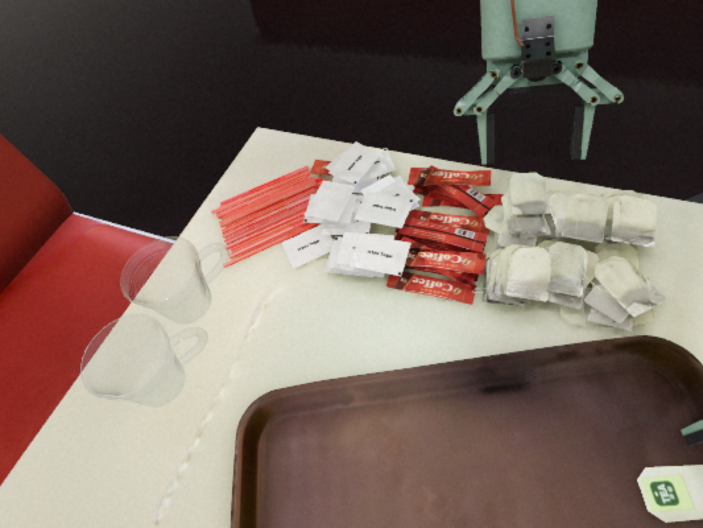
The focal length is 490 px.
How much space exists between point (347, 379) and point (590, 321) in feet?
0.794

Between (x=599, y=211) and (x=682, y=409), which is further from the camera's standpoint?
(x=599, y=211)

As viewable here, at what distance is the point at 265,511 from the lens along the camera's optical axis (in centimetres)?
42.6

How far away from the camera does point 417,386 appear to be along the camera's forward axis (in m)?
0.458

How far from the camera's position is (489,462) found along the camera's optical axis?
0.420 meters

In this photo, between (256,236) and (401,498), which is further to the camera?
(256,236)

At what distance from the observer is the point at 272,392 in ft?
1.535

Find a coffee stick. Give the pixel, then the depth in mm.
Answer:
(445, 234), 536 mm

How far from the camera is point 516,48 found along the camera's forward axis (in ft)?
1.455

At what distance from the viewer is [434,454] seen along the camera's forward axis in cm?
43.0

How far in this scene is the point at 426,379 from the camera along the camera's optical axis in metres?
0.455

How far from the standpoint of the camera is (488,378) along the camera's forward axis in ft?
1.488

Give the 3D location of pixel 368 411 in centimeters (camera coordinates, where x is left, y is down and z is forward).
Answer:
(-1.6, 13.9, 46.1)

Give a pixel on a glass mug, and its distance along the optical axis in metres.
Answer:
(123,372), 0.498 metres

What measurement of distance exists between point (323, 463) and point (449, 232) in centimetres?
27.0

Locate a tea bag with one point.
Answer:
[525,190]

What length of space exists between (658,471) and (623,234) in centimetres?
21.5

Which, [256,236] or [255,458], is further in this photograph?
[256,236]

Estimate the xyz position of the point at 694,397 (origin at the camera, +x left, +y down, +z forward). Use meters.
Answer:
(-0.290, 0.113, 0.414)

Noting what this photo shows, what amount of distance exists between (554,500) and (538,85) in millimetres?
366
